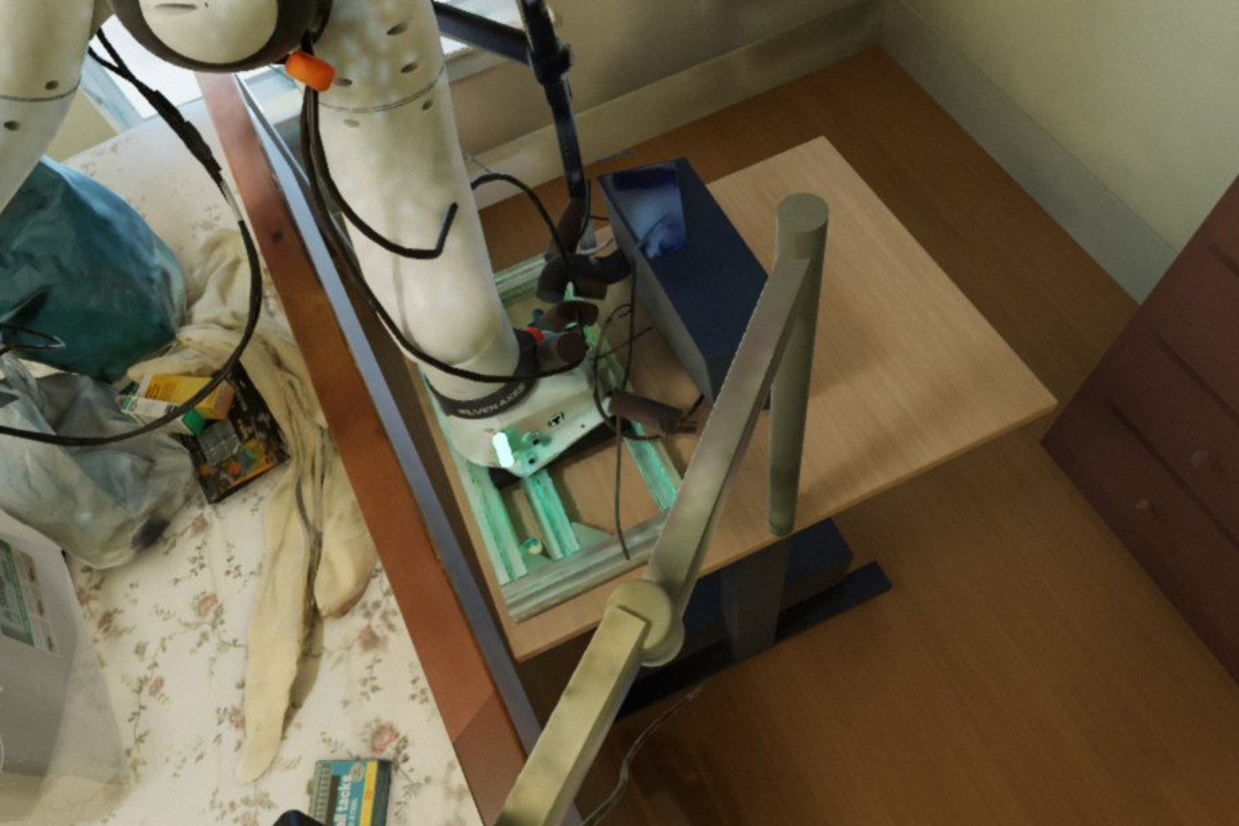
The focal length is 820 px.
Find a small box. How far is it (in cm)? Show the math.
Pixel: (363, 807)
Opposite edges: (310, 798), (387, 806)
Span in the image = √((387 − 310)² + (806 − 798)²) = 77 px
Physical span ≈ 8.7 cm
Distance from the camera = focal length × physical span ÷ span in the image = 820 × 8.7 ÷ 77 = 92.6 cm
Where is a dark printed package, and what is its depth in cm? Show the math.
Pixel: (216, 453)
Opposite edges: (189, 451), (266, 411)
Span in the image = √((266 − 189)² + (451 − 411)²) = 87 px
Physical span ≈ 12.1 cm
Distance from the camera = focal length × physical span ÷ span in the image = 820 × 12.1 ÷ 87 = 114.0 cm
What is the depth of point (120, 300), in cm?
116.3
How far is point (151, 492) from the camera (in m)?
1.13
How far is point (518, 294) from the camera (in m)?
1.20
